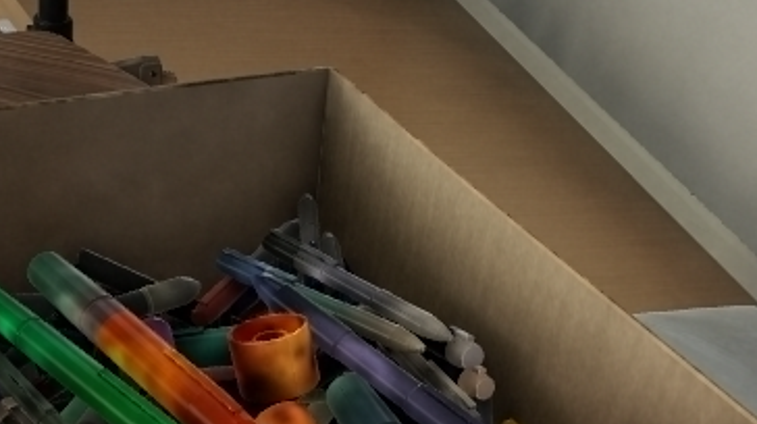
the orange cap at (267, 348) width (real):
2.5 centimetres
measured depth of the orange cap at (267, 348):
35.1 centimetres
